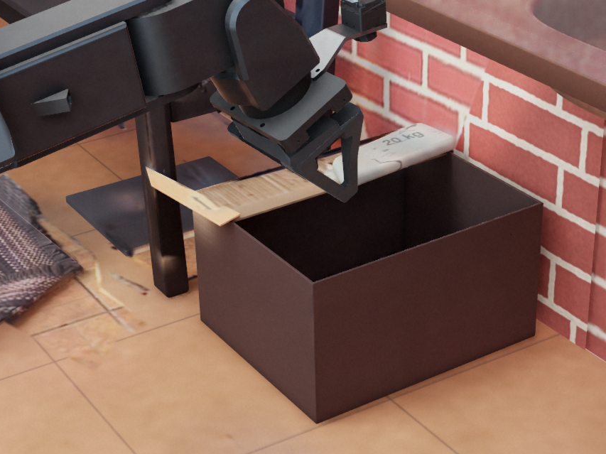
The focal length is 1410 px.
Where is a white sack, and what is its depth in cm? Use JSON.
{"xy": [408, 141], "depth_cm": 271.1}
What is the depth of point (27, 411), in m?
2.51
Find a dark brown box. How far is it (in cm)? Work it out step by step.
Position in the image: (445, 224)
Opposite edges: (198, 297), (538, 279)
Size in the image = √((538 − 198)² + (297 − 279)²) = 340 px
Physical size ≈ 63.3 cm
Distance = focal length × physical size / size in the image = 1410 × 63.3 / 340 = 262.5 cm
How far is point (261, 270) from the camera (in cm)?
245.2
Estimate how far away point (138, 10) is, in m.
0.92
